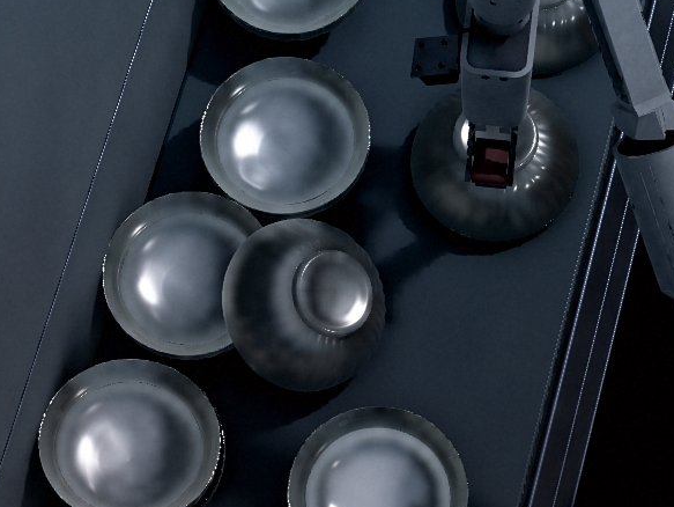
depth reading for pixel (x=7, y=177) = 1.43 m
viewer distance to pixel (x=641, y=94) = 1.42 m
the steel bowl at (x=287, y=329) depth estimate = 1.62 m
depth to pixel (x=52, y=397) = 1.62 m
